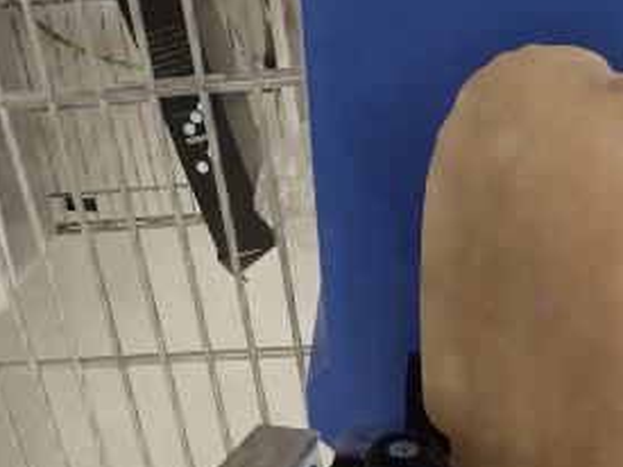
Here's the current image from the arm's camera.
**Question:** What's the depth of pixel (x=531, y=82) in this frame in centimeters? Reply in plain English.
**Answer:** Somewhere near 10.9 cm.

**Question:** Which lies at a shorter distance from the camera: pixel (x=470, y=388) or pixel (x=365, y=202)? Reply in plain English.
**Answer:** Pixel (x=470, y=388) is nearer the lens.

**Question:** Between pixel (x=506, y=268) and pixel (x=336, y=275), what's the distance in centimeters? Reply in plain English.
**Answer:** About 7.4 cm, straight-line.

